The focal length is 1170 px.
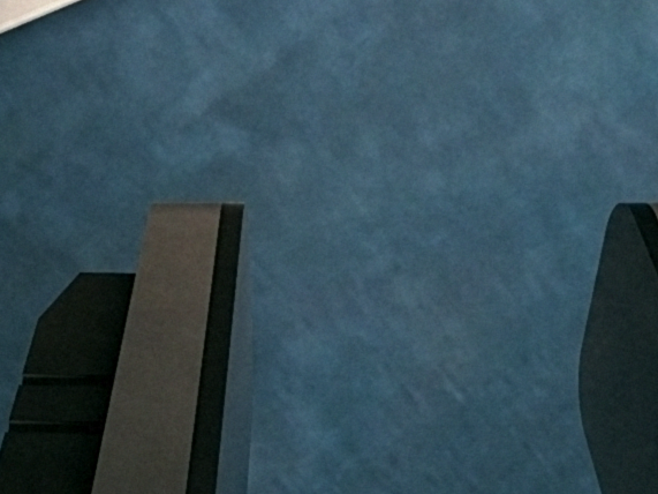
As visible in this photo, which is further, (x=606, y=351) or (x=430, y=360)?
(x=430, y=360)

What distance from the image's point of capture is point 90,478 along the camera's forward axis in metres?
0.068

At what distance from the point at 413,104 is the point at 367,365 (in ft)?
0.213

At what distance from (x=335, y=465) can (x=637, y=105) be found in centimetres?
11.4

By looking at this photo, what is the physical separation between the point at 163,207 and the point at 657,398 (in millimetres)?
36

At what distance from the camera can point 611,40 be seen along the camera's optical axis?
0.270 meters

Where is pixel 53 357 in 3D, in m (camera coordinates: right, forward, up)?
(-0.018, 0.076, -0.007)

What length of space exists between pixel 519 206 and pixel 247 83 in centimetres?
7.1

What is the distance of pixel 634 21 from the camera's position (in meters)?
0.269

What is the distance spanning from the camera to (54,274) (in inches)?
11.47

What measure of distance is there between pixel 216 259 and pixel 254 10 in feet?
0.672

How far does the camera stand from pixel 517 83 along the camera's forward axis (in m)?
0.274

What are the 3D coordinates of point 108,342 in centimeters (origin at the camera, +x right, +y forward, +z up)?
(-1.5, 7.7, -0.6)

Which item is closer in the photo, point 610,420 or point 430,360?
point 610,420

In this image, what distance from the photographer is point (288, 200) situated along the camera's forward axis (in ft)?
0.930

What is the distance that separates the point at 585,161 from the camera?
276 millimetres

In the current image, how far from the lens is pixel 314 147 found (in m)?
0.280

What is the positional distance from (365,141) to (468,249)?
36 mm

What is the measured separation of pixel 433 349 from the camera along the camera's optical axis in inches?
11.36

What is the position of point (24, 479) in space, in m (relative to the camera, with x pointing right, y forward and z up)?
(-0.018, 0.068, -0.014)

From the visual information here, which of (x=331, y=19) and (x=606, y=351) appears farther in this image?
(x=331, y=19)
